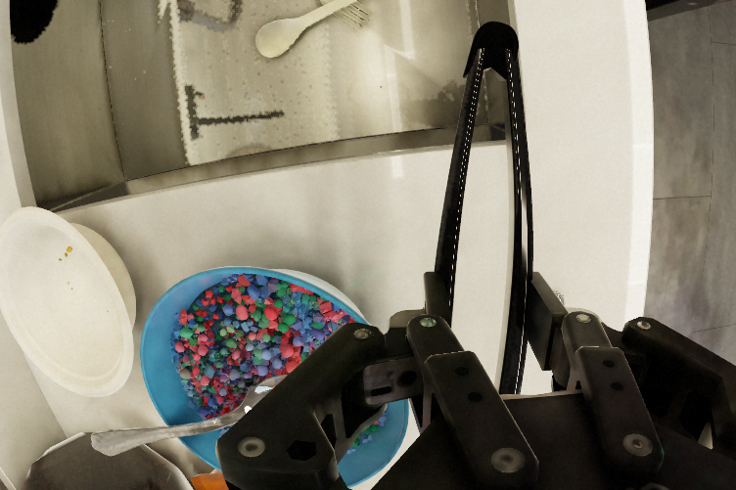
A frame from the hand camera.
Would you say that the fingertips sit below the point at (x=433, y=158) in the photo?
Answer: Yes.
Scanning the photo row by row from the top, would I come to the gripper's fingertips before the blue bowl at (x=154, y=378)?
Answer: Yes.
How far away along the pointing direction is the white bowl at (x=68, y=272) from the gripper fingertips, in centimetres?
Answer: 12.6
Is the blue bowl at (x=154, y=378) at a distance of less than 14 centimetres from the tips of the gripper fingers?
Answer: No.
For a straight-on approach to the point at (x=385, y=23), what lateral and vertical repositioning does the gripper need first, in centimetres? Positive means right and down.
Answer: [-4.5, -14.5]
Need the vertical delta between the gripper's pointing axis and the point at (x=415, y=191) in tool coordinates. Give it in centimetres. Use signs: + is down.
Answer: -1.6
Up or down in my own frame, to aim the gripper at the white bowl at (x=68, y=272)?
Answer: down
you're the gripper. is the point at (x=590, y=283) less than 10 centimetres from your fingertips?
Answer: No.
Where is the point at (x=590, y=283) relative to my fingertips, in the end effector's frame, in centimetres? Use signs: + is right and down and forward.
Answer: [9.8, 4.5, 10.3]
